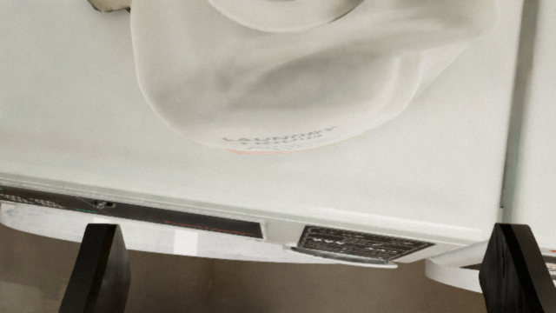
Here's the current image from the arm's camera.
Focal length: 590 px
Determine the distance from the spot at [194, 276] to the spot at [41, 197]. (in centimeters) Somewhere around 103 centimeters.
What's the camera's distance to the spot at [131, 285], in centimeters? Its depth is about 156 centimeters.
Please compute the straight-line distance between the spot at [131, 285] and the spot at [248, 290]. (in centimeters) The distance is about 31 centimeters.
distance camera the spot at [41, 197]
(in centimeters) That's 57 centimeters.
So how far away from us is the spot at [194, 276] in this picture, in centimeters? Approximately 156 centimeters.
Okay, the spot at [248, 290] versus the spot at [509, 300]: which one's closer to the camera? The spot at [509, 300] is closer.
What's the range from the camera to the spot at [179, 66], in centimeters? The camera is 24 centimeters from the spot at [179, 66].
